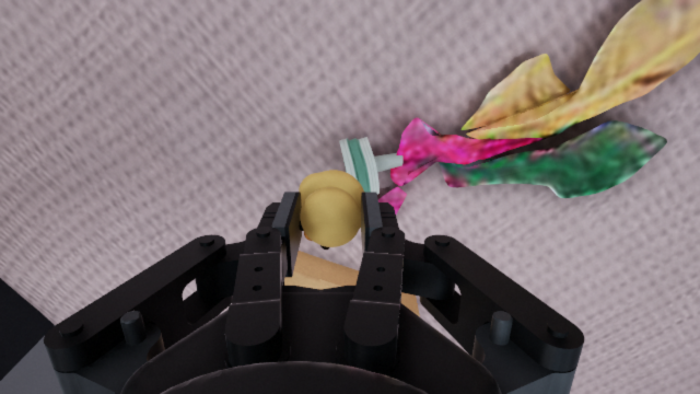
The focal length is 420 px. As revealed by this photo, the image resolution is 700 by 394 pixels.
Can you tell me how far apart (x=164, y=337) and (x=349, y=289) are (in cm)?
5.6

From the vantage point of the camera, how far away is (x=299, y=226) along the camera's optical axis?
18.7 cm

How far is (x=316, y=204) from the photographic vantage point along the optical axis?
0.179 meters

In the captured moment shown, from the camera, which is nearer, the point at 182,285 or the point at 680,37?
the point at 182,285

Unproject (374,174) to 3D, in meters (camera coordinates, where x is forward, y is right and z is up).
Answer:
(0.246, 0.014, 0.013)

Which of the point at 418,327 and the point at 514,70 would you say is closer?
the point at 418,327

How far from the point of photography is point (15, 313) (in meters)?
0.430

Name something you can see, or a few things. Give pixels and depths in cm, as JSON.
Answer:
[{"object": "yellow chick toy", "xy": [331, 192], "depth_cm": 18.2}, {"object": "colourful feather shuttlecock", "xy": [611, 153], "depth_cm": 25.7}]

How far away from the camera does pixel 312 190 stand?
19.1cm

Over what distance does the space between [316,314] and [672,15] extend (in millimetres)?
243

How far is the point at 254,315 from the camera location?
0.098m

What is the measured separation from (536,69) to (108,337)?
0.240 metres

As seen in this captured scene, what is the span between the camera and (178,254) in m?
0.137

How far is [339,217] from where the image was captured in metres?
0.177

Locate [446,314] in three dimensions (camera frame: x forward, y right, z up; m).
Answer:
(0.140, 0.032, -0.039)

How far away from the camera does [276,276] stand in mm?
117

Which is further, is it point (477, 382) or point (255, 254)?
point (255, 254)
